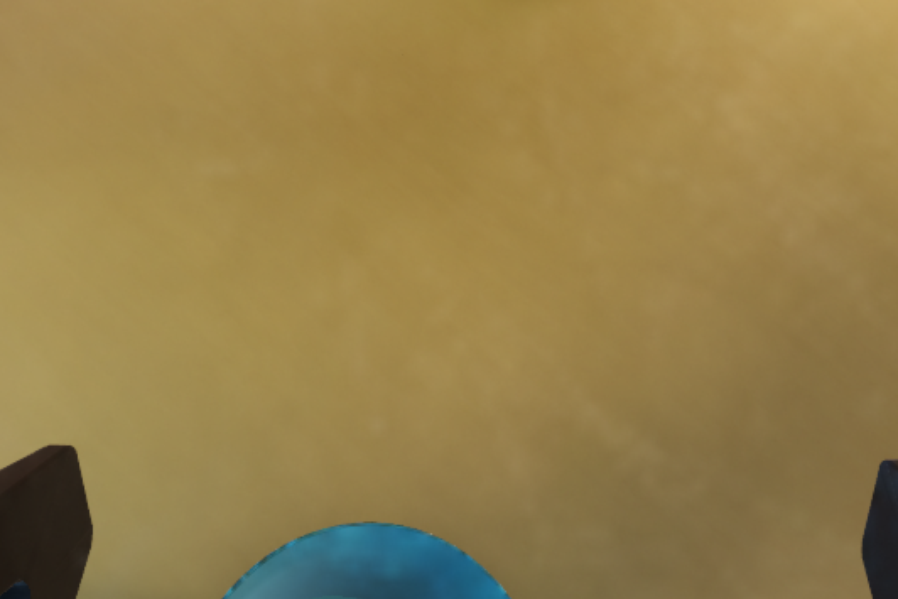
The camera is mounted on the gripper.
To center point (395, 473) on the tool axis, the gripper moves 28 mm left and 128 mm down.
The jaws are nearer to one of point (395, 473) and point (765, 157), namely point (395, 473).
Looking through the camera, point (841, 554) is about 338 mm away.
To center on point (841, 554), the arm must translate right.
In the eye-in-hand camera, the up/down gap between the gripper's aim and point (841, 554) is 178 mm down.
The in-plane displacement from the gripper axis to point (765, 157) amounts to 120 mm right and 89 mm down.
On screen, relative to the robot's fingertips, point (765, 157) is higher.
